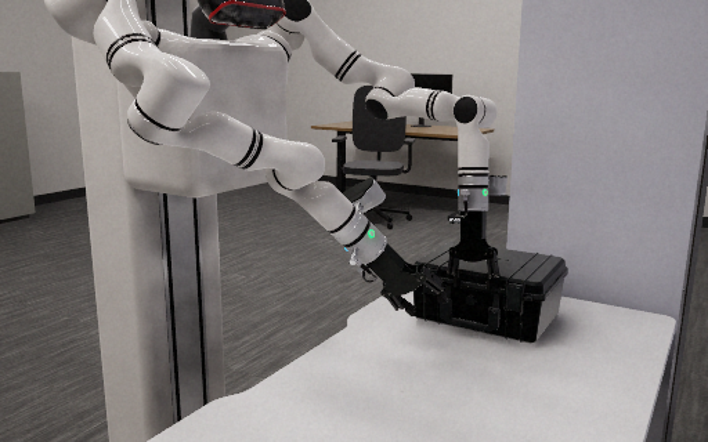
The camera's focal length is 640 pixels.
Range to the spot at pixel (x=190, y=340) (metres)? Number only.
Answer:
1.35
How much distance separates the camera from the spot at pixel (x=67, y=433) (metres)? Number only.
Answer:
2.24
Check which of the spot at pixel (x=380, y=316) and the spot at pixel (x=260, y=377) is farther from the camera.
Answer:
spot at pixel (x=260, y=377)
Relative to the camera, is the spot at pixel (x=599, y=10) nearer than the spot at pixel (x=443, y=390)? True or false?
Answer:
false
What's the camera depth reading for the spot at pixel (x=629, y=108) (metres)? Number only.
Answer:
1.37
